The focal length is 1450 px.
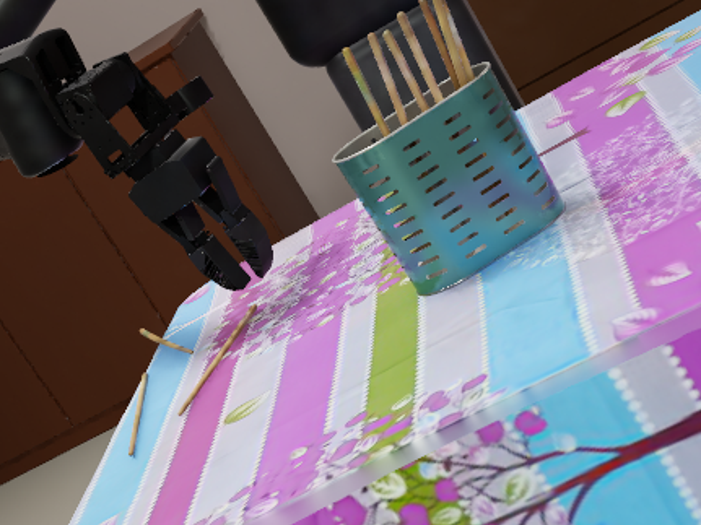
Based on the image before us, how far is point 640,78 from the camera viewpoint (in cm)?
151.5

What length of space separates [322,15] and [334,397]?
70.0 centimetres

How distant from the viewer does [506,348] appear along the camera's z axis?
1045mm

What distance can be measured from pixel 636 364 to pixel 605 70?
733 mm

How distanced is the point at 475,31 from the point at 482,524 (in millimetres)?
876

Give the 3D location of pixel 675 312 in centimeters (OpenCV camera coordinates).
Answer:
(20.4, 3.3, 94.5)

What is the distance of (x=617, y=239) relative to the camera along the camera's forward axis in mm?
1125

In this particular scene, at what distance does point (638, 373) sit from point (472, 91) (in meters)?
0.34

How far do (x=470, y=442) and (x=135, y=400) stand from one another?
0.57 meters

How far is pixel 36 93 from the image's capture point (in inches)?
56.26

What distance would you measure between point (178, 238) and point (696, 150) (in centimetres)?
52.6

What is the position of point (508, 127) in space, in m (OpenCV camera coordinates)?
(0.128, -0.110, 1.227)

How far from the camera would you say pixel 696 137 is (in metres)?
1.25

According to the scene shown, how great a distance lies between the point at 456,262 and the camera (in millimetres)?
1229

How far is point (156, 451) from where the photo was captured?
4.187 feet

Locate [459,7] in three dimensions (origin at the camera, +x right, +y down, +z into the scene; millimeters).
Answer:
(124, -294, 1737)

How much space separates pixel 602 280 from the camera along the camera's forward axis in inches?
41.93

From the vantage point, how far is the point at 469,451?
0.98 metres
